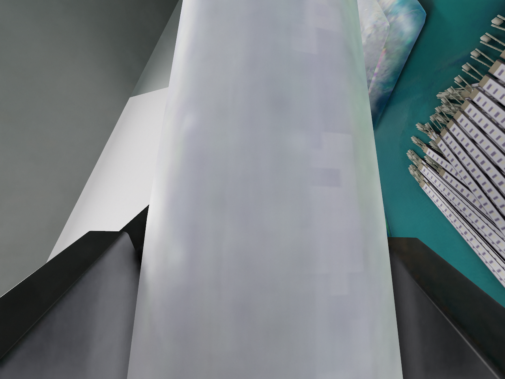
* **Euclidean distance to the white strip at pixel (x=494, y=108) from fingertips:** 11.0 inches
